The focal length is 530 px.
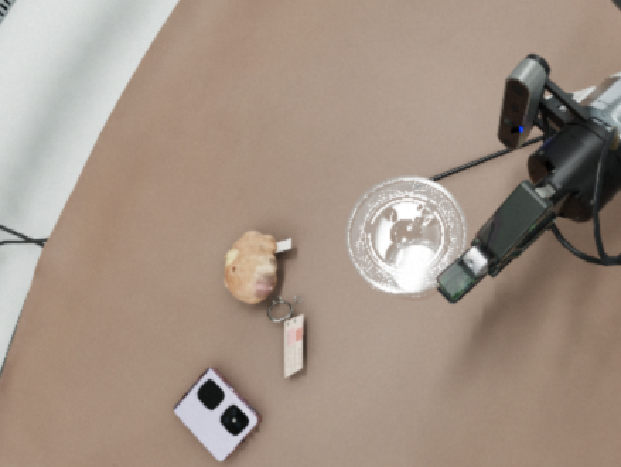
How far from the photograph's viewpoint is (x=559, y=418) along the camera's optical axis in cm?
51.3

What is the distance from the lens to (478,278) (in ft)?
1.291

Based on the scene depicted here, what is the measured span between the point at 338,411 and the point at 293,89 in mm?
400

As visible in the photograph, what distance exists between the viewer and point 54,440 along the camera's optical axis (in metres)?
0.660

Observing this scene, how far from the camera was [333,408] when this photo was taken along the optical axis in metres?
0.578

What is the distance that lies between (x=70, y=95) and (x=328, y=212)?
1.610 feet

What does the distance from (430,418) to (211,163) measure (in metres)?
0.410

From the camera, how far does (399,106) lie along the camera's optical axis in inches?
25.16

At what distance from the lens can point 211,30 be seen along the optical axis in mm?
732

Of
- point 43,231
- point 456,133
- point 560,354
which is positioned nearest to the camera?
point 560,354

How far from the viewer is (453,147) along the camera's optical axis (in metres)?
0.611

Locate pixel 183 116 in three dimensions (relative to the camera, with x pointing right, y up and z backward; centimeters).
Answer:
(-17.8, 15.7, -71.2)

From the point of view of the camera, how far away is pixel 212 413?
594 millimetres

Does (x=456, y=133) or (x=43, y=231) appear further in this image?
(x=43, y=231)

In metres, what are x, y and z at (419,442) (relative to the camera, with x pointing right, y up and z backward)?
(0.112, -0.229, -0.546)

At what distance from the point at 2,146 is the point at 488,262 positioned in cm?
81.3

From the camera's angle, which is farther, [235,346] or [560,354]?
[235,346]
